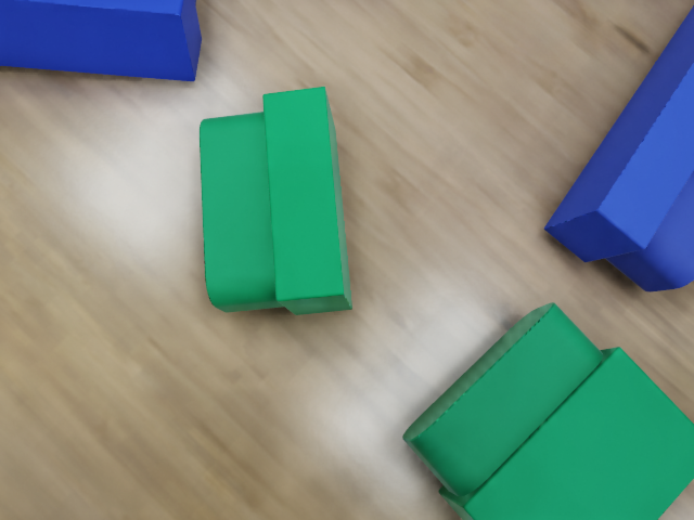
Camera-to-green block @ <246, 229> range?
177 millimeters.
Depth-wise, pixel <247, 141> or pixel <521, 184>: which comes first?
Pixel <247, 141>.
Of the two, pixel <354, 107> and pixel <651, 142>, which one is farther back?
Pixel <354, 107>.
